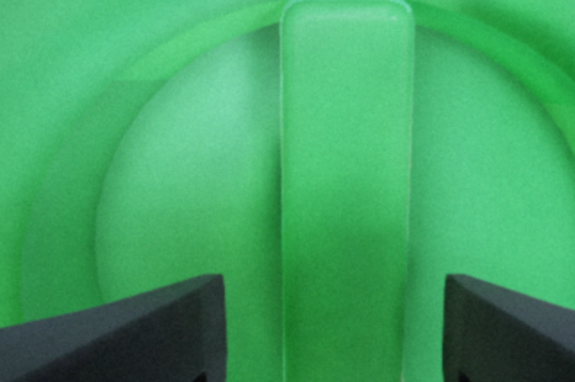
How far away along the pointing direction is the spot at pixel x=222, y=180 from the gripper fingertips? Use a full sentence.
The along-axis distance from the fingertips to the spot at pixel x=222, y=180 works out to 0.6 inches.
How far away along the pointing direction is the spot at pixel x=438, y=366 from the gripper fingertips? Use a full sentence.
The along-axis distance from the fingertips to the spot at pixel x=438, y=366 works out to 0.6 inches.
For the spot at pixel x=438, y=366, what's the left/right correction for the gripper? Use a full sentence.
To line the gripper up with the spot at pixel x=438, y=366, it needs to move 0.6 inches to the right.
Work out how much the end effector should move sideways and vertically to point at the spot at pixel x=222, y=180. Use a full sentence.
To face the spot at pixel x=222, y=180 head-on, the hand should translate 0.7 inches to the left and 0.6 inches up.
